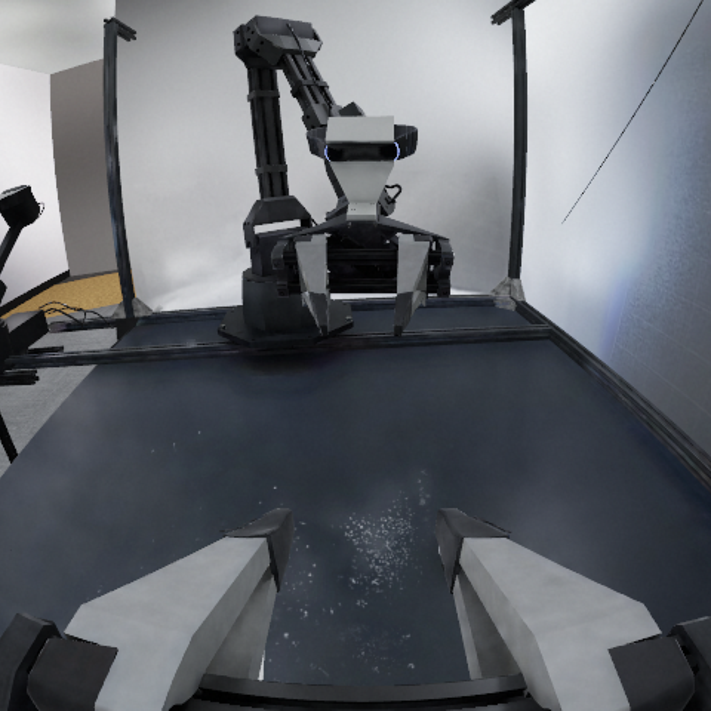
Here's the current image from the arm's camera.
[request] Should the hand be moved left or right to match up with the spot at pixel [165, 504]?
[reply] left
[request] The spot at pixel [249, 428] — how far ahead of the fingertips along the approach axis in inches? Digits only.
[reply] 12.1
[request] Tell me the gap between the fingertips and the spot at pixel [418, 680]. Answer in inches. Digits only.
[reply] 6.3
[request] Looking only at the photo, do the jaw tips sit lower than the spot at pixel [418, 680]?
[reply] no
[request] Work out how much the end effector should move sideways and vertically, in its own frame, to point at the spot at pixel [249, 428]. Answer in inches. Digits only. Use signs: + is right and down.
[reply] (-5.0, 5.2)
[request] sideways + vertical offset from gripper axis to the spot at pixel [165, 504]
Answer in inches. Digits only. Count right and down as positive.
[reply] (-7.1, 5.7)
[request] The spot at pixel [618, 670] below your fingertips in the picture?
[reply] yes
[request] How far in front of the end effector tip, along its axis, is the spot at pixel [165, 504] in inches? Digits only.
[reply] 7.1
